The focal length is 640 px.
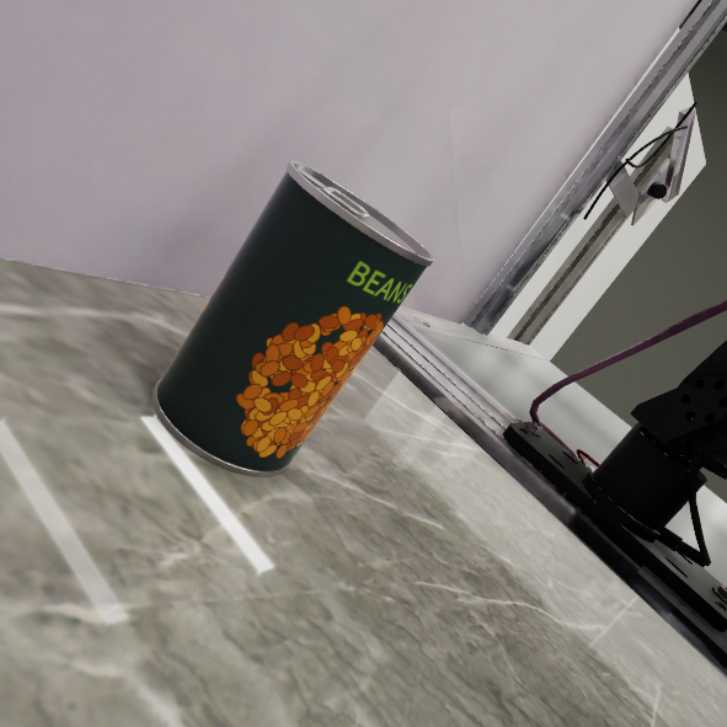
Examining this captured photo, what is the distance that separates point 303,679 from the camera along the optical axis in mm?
186

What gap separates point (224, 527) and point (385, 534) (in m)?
0.083

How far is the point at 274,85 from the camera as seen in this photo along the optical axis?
1.368ft

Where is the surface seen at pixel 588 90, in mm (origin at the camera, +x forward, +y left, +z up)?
(684, -247, 299)

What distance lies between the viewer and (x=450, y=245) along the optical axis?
70.1 centimetres

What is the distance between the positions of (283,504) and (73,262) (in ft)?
0.796

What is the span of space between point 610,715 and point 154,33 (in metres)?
0.396

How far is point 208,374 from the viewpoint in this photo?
0.243 metres

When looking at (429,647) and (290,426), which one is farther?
(290,426)

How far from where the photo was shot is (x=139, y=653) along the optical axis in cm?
16.4

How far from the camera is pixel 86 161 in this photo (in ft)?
1.212

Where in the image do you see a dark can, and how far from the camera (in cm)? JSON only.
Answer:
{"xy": [347, 268], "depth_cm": 22.3}

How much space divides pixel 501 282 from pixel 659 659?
0.554 metres

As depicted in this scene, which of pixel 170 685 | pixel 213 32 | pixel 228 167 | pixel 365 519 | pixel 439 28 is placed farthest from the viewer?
pixel 439 28

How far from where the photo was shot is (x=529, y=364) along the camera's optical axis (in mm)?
862

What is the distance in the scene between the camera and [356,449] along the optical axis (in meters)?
0.334

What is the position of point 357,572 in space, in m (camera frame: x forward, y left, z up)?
(0.244, 0.002, -0.080)

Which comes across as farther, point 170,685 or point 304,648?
point 304,648
